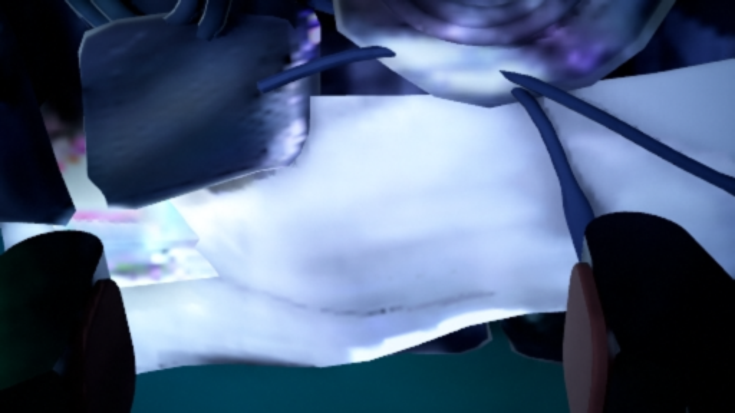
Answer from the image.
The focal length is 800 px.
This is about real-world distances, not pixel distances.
The distance separating the point at (68, 53) and the point at (104, 146) is roughly 0.053 m.
Comparing how far the dark blue cable at pixel (574, 210) and the point at (316, 336) are from the camera, the farther is the point at (316, 336).
Comparing the point at (68, 53) with the dark block at pixel (139, 95), the nearer to the camera is the dark block at pixel (139, 95).
